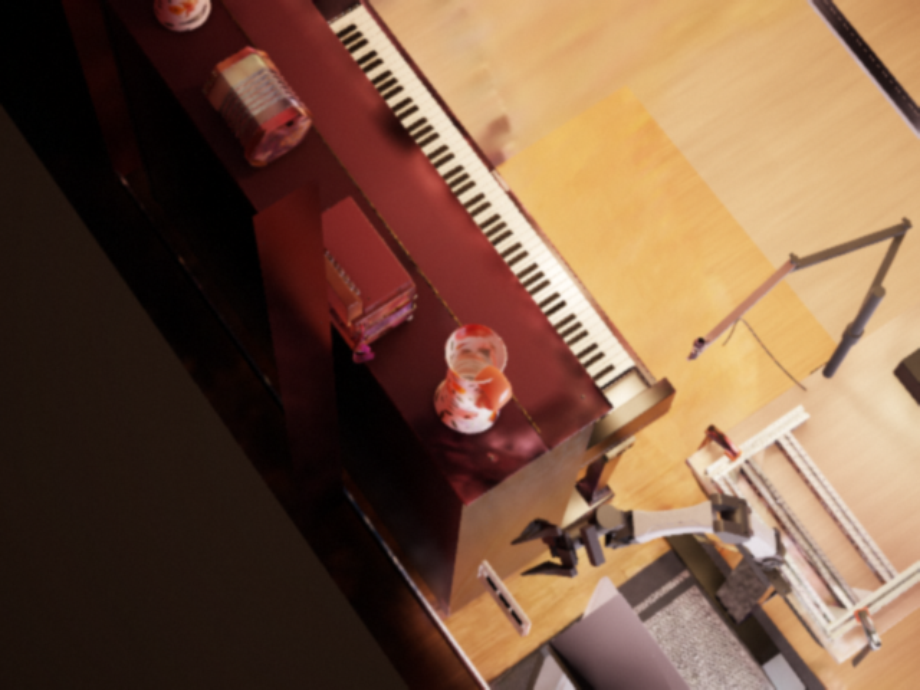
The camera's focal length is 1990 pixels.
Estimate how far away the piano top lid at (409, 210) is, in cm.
472.6
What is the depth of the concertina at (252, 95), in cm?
454.1
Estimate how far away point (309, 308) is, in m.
4.104
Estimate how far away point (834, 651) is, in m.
4.706
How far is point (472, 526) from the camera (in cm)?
459.9
